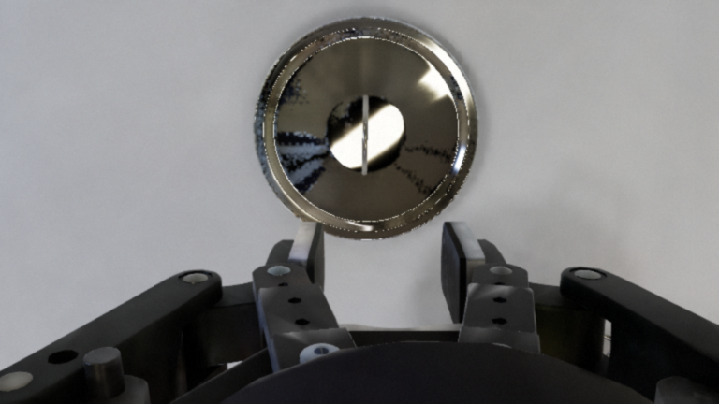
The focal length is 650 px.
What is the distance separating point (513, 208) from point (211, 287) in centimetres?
19.1

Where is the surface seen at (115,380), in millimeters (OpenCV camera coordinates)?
(-39, 29, 105)

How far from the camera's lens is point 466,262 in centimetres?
15.8

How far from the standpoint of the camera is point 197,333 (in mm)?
140

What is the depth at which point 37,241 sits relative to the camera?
12.16 inches

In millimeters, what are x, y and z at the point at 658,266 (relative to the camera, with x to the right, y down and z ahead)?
(141, 31, 305)

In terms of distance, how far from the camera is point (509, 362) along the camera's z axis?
5.7cm

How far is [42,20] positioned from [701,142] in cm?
29.7

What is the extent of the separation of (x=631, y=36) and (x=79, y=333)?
252 millimetres

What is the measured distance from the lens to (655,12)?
0.908ft

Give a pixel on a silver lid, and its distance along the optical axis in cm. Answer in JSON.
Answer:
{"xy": [366, 116], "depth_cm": 27.6}

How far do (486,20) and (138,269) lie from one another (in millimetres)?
198

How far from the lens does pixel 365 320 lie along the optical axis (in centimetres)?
31.5

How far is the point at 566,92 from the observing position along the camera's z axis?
0.937 feet

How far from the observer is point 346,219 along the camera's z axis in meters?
0.30

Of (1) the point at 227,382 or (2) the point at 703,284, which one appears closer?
(1) the point at 227,382

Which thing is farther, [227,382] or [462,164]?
[462,164]
